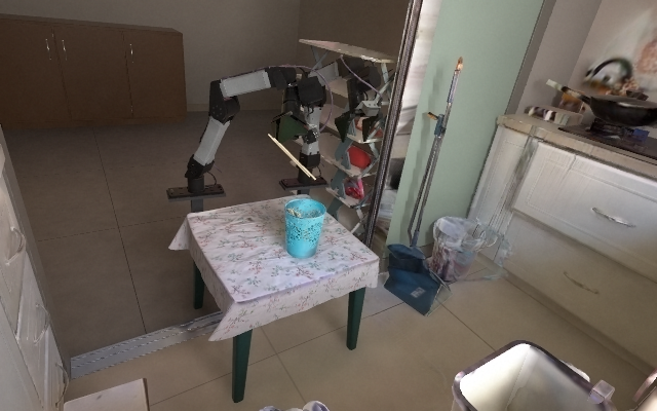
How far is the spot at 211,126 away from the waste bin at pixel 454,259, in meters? It comes to 1.26 meters.
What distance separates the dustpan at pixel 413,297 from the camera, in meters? About 1.71 meters.
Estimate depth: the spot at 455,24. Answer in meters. 1.37 meters or so.
